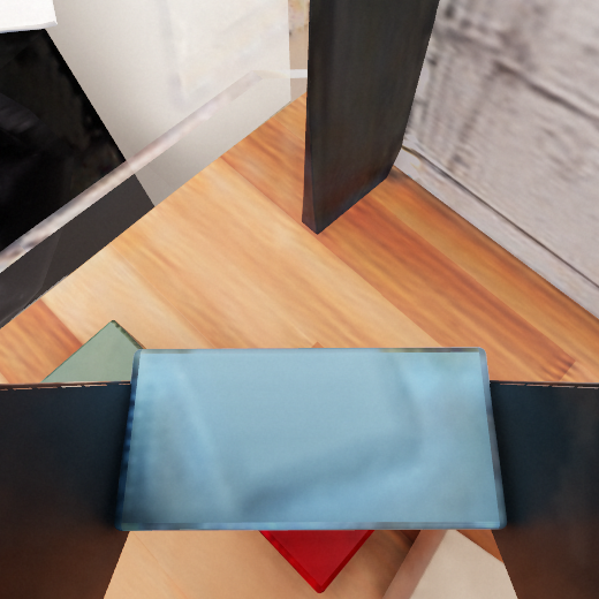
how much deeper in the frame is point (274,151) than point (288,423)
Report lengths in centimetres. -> 13.6 cm
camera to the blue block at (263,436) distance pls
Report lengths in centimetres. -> 7.6 cm
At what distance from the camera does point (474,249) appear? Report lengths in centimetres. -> 19.2 cm
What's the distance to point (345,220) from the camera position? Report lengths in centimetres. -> 19.8 cm
